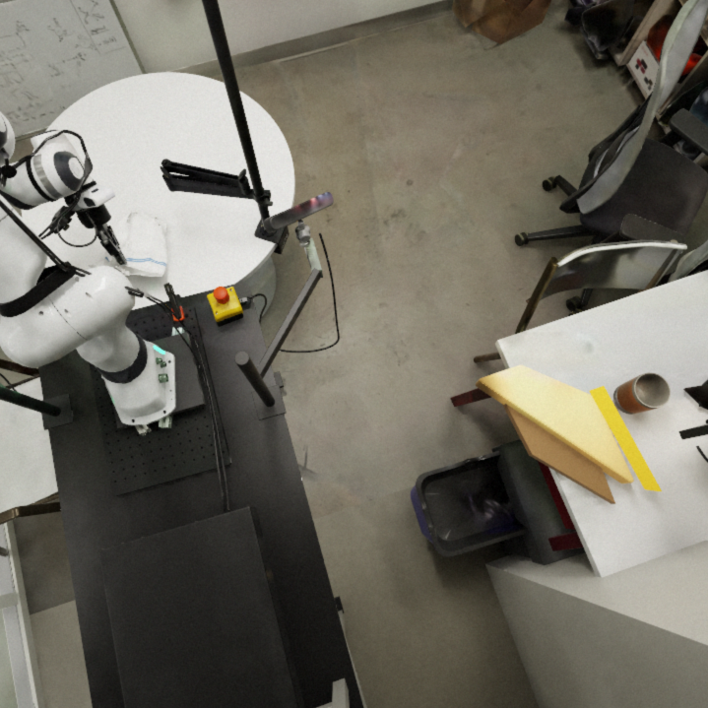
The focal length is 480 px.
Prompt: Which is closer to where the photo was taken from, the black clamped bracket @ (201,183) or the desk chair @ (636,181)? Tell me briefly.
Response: Pretty sure it's the black clamped bracket.

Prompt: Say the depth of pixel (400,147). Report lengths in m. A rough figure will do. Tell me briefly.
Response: Around 2.6 meters.

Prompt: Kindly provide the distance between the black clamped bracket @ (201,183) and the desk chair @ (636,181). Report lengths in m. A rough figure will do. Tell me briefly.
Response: Looks like 1.7 meters.

